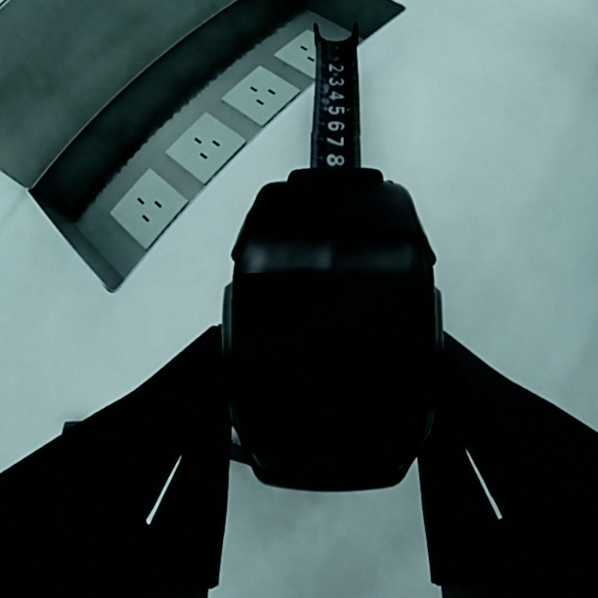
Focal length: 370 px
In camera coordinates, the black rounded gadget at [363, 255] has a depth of 0.068 m.
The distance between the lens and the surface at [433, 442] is 0.081 m.
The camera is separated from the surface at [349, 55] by 0.167 m.
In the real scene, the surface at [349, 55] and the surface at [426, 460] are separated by 0.191 m, point to point.
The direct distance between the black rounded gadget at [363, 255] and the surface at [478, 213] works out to 0.163 m.
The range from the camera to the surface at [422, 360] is 0.061 m.
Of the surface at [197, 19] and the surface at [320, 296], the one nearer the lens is the surface at [320, 296].
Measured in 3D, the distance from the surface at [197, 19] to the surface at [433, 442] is 0.293 m.
